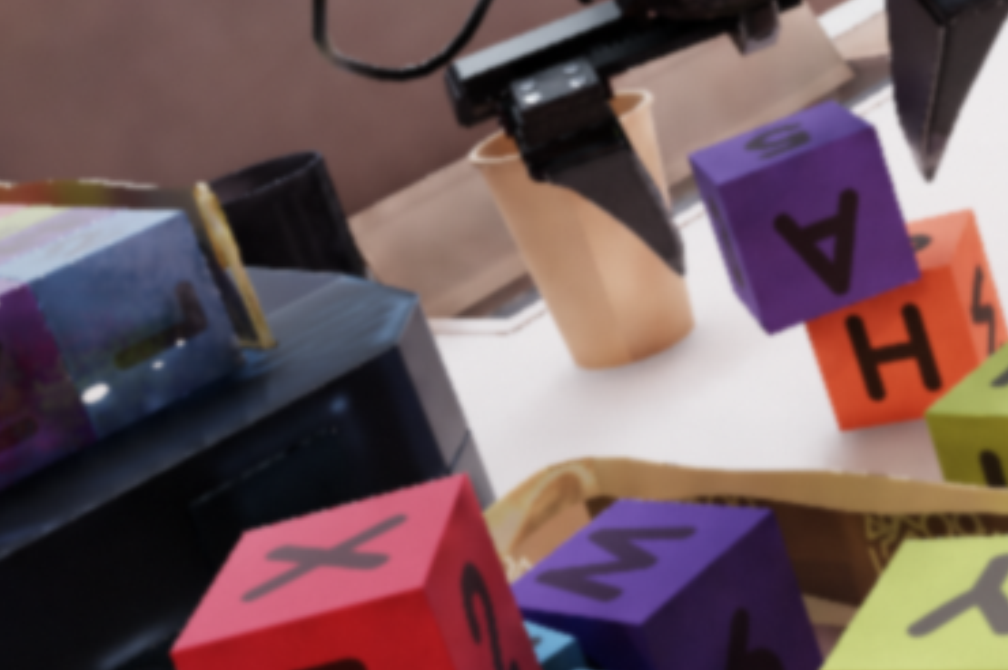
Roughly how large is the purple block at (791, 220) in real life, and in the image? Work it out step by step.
Physical span ~ 6.0 cm
Edges: (719, 248), (893, 183)
Span in the image = sqrt((893 - 719)**2 + (248 - 183)**2) = 186 px
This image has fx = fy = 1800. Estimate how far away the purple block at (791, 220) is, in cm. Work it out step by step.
Distance = focal length * physical span / span in the image = 1800 * 6.0 / 186 = 58.1 cm
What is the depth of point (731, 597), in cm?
40.4
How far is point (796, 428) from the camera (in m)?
0.592
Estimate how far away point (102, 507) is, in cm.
48.0
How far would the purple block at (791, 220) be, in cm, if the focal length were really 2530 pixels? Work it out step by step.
Distance = focal length * physical span / span in the image = 2530 * 6.0 / 186 = 81.6 cm
